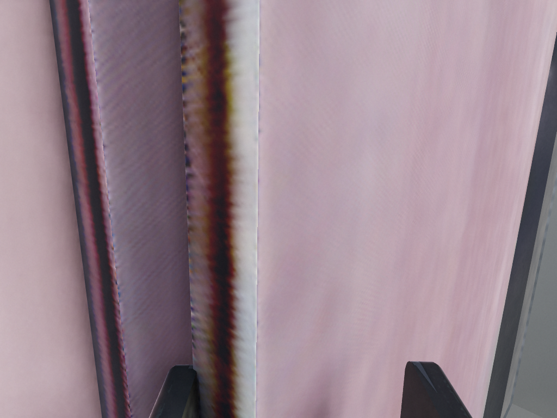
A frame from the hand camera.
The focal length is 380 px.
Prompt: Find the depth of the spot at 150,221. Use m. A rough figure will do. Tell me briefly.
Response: In this image, the depth of the spot at 150,221 is roughly 0.08 m.

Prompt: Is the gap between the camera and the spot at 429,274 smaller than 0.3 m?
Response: yep

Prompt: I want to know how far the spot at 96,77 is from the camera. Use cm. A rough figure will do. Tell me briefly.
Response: From the viewpoint of this photo, the spot at 96,77 is 7 cm away.

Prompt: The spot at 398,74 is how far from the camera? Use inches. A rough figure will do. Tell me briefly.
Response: The camera is separated from the spot at 398,74 by 4 in.

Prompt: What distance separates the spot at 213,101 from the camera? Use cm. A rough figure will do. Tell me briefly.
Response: The distance between the lens and the spot at 213,101 is 6 cm.

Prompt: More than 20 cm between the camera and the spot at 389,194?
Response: nope

